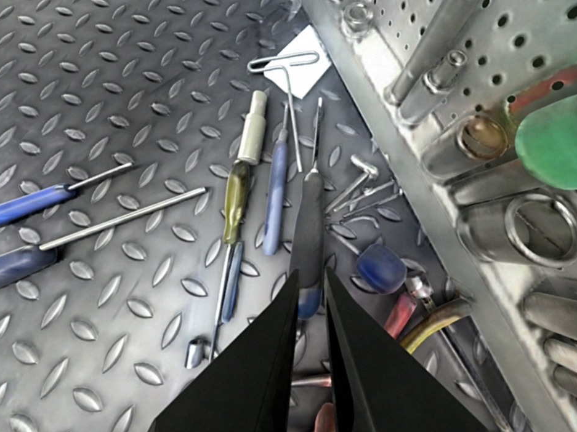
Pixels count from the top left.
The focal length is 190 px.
1. Lateral offset, tool tip to the blue stubby screwdriver at pixel (x=380, y=261) in centimetres? Just the number. Count right as positive.
5.1
2. What's the offset between my fingertips and the large steel socket at pixel (x=491, y=239), per axis of my own frame in centimetres? Just the number. Positive means right and up and forward.
(10.8, 1.5, 1.6)
3. With 3.1 cm more along my pointing direction, would I still be short of the dark grey handled screwdriver at pixel (x=314, y=184)? True or false?
True
4. Is the pointing axis of your fingers within 3 cm of the spot at (x=254, y=248)? True or false?
False
5. What distance along the pointing axis separates the jaws from the blue stubby screwdriver at pixel (x=380, y=261) in centimetres? Just the number.
3.0
6. Robot hand: nearer to the spot at (x=51, y=36) or to the white paper sheet at pixel (x=299, y=82)?
white paper sheet at pixel (x=299, y=82)
